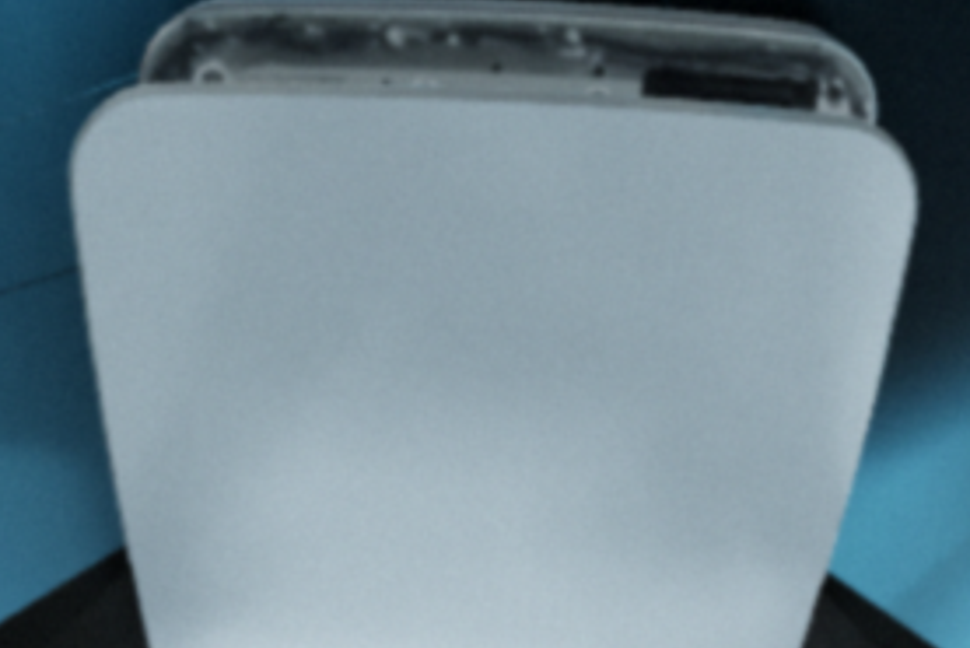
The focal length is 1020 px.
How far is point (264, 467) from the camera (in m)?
0.098
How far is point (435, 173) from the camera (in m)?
0.084
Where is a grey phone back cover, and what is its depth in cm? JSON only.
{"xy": [432, 338], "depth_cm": 9.1}
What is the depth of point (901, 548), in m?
0.139
